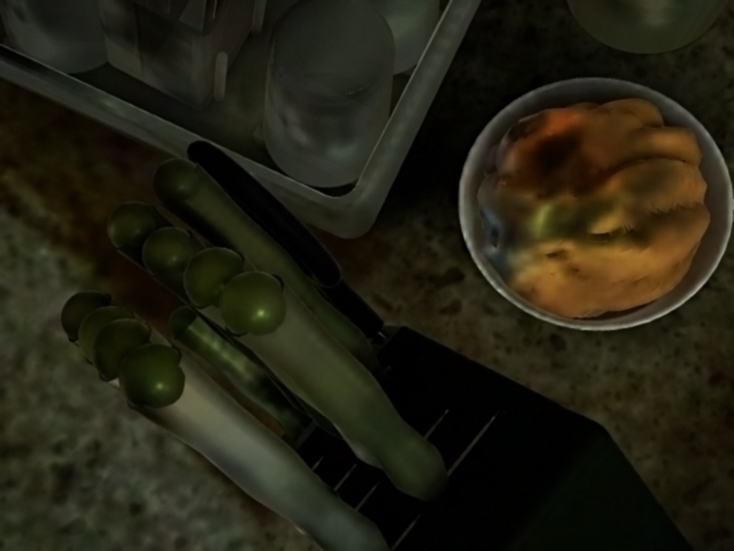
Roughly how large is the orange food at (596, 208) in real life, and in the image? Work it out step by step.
True size ≈ 11.2 cm
Endpoints: (481, 220), (703, 198)
Apparent size = √((703 − 481)² + (220 − 198)²) = 223 px
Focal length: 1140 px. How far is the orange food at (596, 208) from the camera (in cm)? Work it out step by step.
Distance = focal length × true size / apparent size = 1140 × 11.2 / 223 = 57.3 cm
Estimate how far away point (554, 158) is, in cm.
57.7
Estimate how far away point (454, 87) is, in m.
0.691
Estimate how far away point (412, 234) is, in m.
0.665
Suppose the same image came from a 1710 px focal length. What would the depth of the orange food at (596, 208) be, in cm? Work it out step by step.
Distance = focal length × true size / apparent size = 1710 × 11.2 / 223 = 85.9 cm
